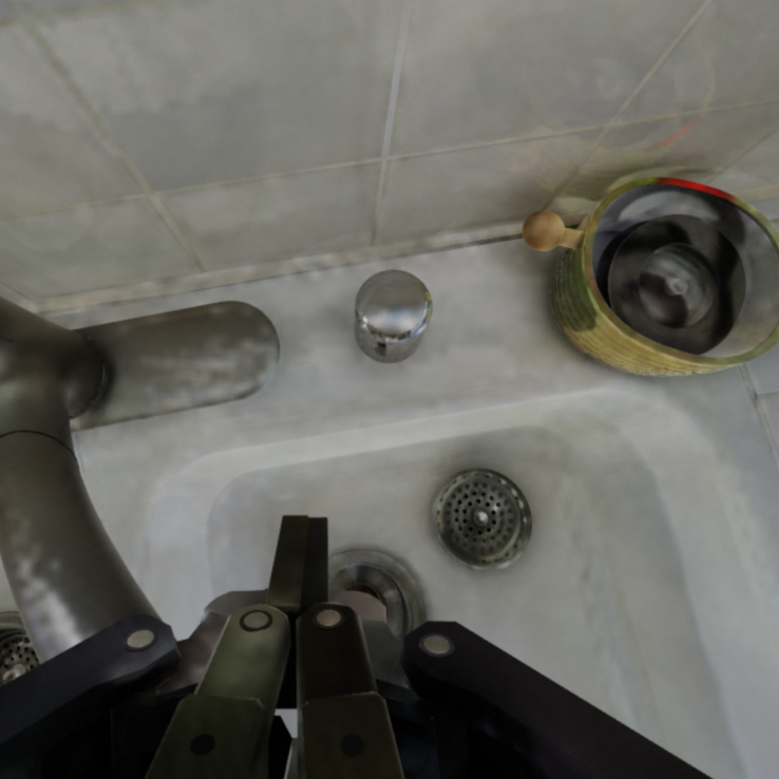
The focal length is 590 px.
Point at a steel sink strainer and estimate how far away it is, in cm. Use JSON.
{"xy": [470, 513], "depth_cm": 51.9}
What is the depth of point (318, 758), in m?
0.072
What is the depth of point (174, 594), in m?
0.410
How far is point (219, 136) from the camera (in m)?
0.236
